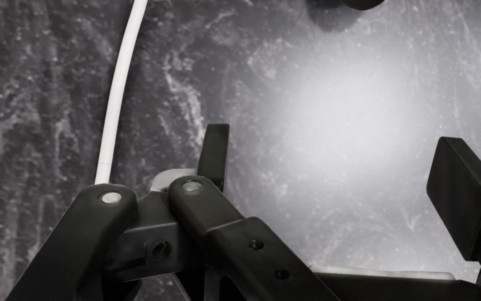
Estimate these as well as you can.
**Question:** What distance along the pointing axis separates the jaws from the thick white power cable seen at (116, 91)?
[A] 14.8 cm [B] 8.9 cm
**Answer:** A

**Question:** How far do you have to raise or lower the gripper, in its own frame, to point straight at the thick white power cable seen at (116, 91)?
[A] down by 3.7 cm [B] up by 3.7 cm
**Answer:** A

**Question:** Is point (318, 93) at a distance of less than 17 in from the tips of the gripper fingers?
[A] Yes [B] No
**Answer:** A

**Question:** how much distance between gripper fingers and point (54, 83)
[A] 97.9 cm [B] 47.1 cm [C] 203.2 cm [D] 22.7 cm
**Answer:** D

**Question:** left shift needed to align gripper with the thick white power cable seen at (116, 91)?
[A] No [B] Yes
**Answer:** B

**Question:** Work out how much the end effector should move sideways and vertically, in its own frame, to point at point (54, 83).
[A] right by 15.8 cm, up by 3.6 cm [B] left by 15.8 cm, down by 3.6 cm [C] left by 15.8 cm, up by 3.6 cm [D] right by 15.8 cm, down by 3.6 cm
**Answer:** B

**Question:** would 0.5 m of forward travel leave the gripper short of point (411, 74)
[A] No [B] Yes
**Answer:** A

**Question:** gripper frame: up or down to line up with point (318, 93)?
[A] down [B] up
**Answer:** A

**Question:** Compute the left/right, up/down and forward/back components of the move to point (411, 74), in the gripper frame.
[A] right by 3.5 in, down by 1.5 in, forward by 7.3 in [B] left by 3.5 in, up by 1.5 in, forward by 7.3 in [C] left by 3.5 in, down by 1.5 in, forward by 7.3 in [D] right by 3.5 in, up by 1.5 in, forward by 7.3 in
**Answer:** A

